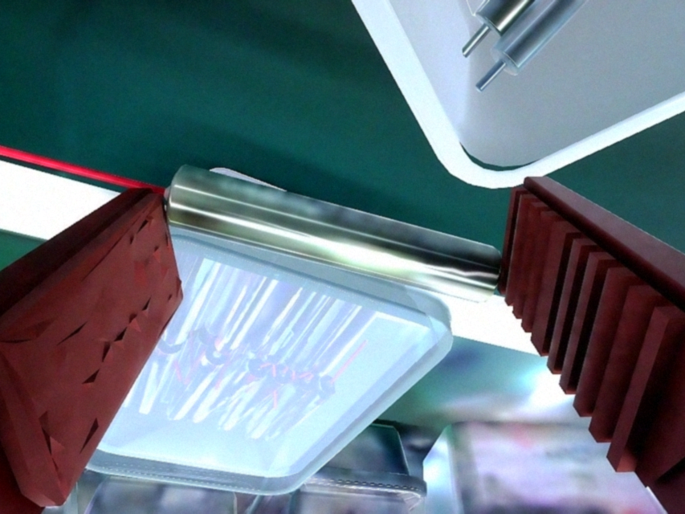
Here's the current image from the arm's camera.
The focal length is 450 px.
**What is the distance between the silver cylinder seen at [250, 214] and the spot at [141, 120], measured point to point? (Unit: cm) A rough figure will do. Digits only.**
12

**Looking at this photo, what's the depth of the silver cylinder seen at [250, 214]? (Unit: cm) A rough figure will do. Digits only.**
8

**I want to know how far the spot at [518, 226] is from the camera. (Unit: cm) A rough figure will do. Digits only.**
7

